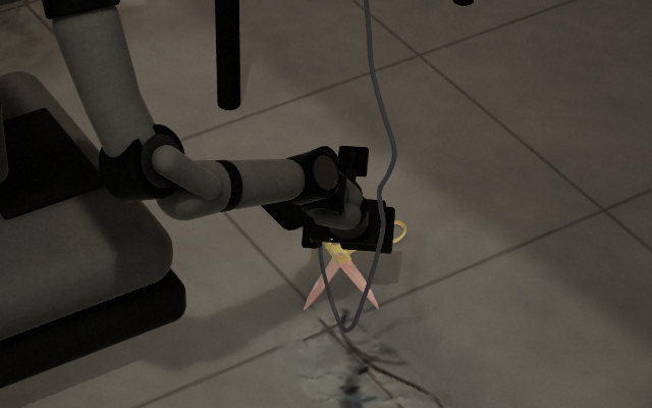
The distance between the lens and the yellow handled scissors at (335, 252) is 8.5 feet.
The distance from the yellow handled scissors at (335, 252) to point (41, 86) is 1.6 feet.
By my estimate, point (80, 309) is 7.6 feet from the camera.
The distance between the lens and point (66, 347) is 7.6 feet.
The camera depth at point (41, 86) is 8.5 feet.
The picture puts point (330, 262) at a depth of 8.5 feet.
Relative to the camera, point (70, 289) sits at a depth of 7.5 feet.
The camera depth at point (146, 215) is 7.8 feet.
